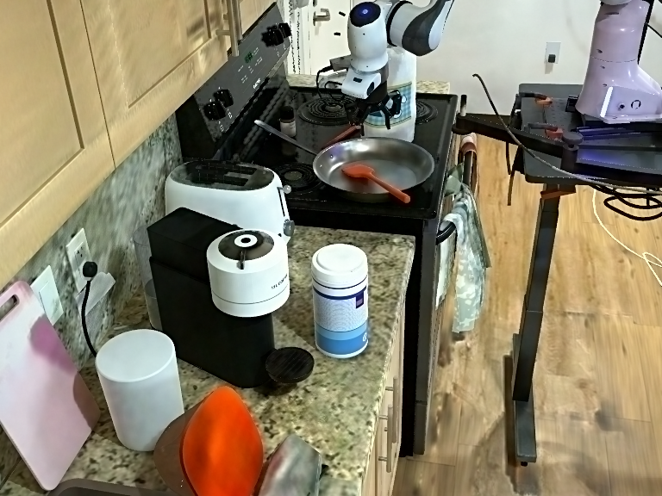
(1) is the camera less than 3 m away from the cutting board at (40, 379)
Solution: Yes.
(2) Where along the depth axis is the red utensil at (359, 171), counting from the camera? No need to be exact. Reply in plain English.
Solution: The red utensil at (359, 171) is at a depth of 2.0 m.
(3) Let me know the depth of the white cylinder at (151, 399). No need to be exact. Reply in plain English.
Solution: The image puts the white cylinder at (151, 399) at a depth of 1.3 m.
(4) What is the Euclidean distance between the red utensil at (359, 171) and the coffee maker at (234, 344)? No need to be exact. Reply in plain English.
Solution: From the red utensil at (359, 171) to the coffee maker at (234, 344) it is 0.7 m.
(5) Depth-wise, how much farther is point (557, 483) than point (209, 461)? No need to be exact. Reply in plain English.
Solution: In this image, point (557, 483) is behind point (209, 461) by roughly 1.1 m.
(6) Give me the depth of the coffee maker at (234, 344). No need to be exact. Reply in plain English.
Solution: As far as I can tell, the coffee maker at (234, 344) is 1.4 m from the camera.
(7) How far from the camera would you say point (519, 358) is? No need to be exact. Reply in plain English.
Solution: In this image, the depth of point (519, 358) is roughly 2.4 m.
(8) What is the distance between the cutting board at (40, 379) and the white cylinder at (151, 399), measured point to point? No need to be exact. Reply in plain English.
Solution: In the real scene, the cutting board at (40, 379) and the white cylinder at (151, 399) are separated by 0.2 m, point to point.
